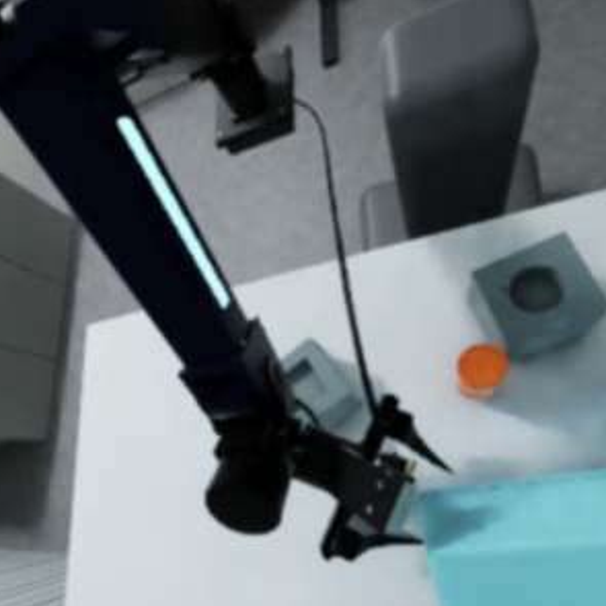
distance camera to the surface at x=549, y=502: 0.27m
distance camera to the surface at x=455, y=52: 0.52m
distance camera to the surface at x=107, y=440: 0.60m
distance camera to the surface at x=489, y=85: 0.51m
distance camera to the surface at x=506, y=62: 0.50m
